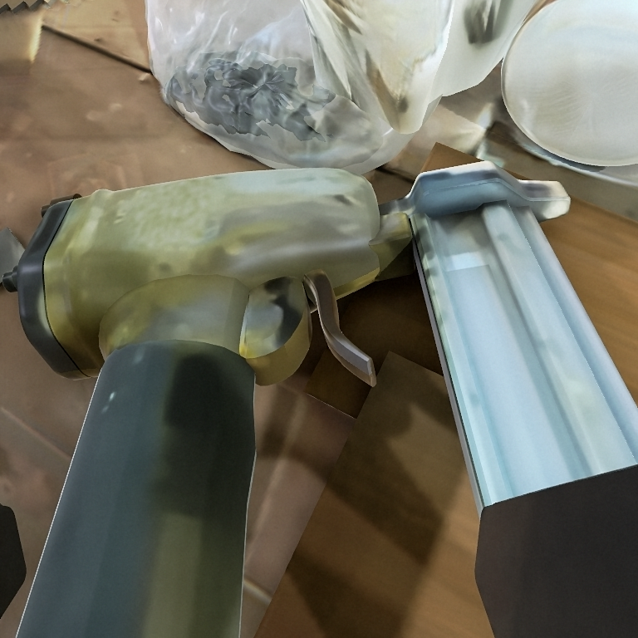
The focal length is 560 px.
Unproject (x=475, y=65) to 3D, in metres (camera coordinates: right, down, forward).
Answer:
(0.061, -0.099, 0.218)

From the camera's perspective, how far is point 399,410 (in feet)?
0.588

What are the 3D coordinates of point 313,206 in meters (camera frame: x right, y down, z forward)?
(-0.002, -0.036, 0.181)

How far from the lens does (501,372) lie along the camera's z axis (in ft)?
0.455

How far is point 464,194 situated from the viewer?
0.598 ft

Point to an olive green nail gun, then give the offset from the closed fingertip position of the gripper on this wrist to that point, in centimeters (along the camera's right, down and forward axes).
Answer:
(201, 296), offset (-2.6, -3.6, 9.2)

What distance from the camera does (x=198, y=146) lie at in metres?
0.266

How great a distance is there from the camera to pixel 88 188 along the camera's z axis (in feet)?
0.856

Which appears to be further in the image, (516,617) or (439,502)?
(439,502)

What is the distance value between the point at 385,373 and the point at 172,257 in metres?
0.077

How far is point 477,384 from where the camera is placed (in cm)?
13.6

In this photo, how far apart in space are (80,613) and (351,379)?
11.7cm

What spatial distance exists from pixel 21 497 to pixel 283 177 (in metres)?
0.157

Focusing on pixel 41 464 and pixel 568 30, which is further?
pixel 41 464

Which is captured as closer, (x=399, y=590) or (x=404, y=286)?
(x=399, y=590)

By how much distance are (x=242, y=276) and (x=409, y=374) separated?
0.203 feet

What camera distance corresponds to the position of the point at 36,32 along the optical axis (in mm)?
297

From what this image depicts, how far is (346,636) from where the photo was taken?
0.171 m
